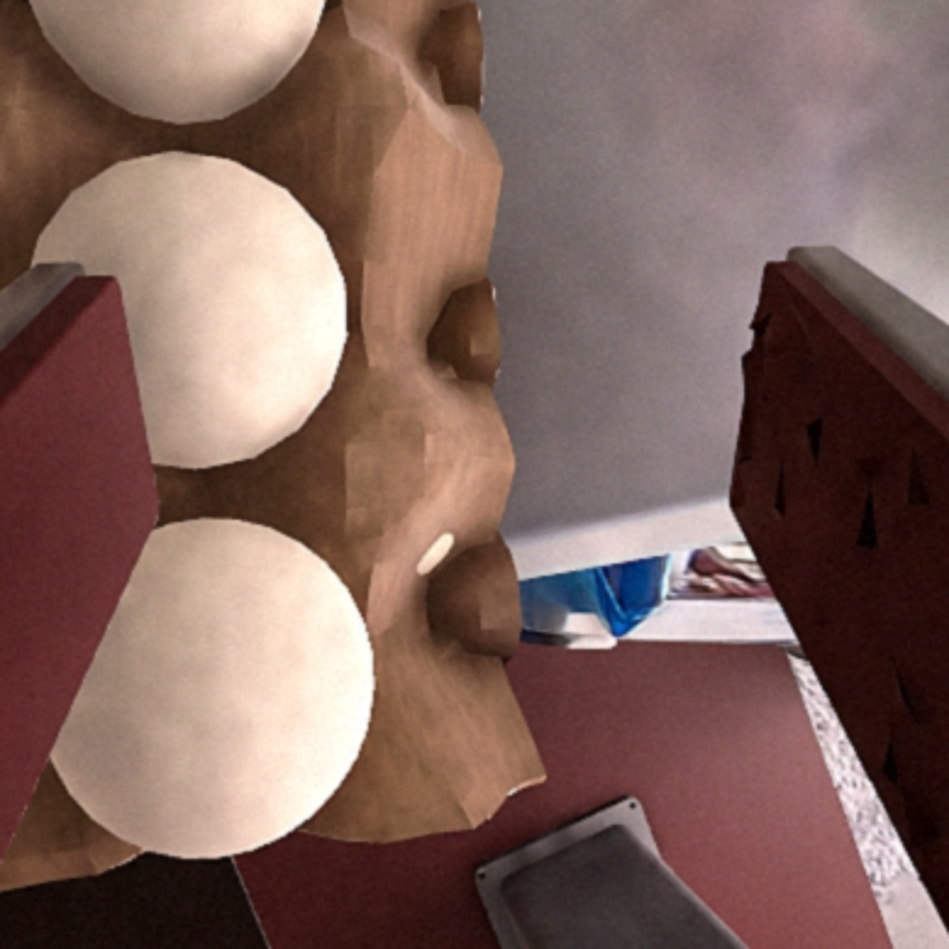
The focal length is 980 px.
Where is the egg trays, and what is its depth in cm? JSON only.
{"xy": [462, 596], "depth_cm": 16.9}
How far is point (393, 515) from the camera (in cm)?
13.0
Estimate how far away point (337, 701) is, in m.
0.113
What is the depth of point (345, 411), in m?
0.134
